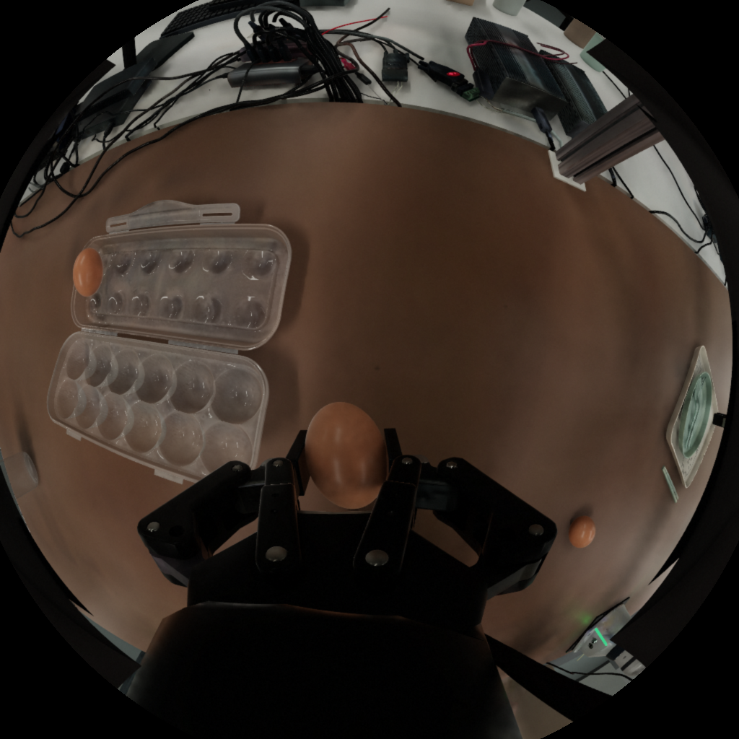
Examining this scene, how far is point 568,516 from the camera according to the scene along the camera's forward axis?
0.294m

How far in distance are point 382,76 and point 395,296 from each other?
28.6 cm

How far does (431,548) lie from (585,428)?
13.10 inches

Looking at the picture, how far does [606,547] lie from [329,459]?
0.584m

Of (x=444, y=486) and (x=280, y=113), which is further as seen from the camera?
(x=280, y=113)

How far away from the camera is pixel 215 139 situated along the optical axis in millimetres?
214

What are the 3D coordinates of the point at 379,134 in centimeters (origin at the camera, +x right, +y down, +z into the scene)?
(1.0, -25.1, 22.6)

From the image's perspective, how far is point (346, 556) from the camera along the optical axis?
6.6 cm

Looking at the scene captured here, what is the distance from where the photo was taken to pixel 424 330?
9.96 inches

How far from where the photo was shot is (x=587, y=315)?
0.856 feet

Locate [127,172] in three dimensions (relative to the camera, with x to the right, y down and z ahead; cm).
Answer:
(-32.5, -26.4, 20.7)

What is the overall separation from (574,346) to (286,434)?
0.329 meters

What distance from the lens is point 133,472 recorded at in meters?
0.253

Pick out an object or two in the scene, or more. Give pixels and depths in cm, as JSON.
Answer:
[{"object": "clear plastic egg carton", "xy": [226, 271], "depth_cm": 22.8}, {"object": "brown egg", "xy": [349, 431], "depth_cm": 12.8}]

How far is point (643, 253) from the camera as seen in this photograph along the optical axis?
257 millimetres

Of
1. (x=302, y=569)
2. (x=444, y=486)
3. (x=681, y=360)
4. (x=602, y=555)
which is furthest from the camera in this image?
(x=602, y=555)

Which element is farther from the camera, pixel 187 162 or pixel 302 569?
pixel 187 162

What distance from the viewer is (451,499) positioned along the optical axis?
106 millimetres
